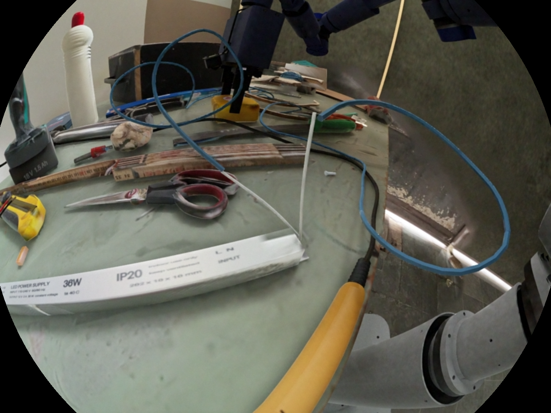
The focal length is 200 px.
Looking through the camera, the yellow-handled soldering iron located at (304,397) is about 5.0 centimetres away.
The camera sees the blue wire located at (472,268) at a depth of 4.7 centimetres.
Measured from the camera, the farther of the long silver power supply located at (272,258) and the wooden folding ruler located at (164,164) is the wooden folding ruler.
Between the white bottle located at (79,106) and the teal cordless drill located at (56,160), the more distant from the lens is the white bottle.
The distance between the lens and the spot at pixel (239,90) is 18.8 centimetres.
